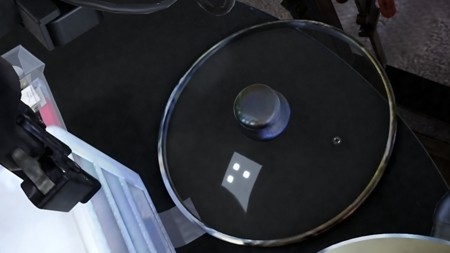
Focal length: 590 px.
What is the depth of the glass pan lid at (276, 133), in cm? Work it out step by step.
Physical span ≈ 27.2 cm
Opposite edges: (166, 188), (388, 78)
Apparent span = √((388 - 166)² + (188 - 78)²) = 248 px
Depth = focal length · physical span / apparent span = 590 · 27.2 / 248 = 64.7 cm
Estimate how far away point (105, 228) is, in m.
0.59
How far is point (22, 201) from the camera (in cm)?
58.0
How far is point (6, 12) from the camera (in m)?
0.31
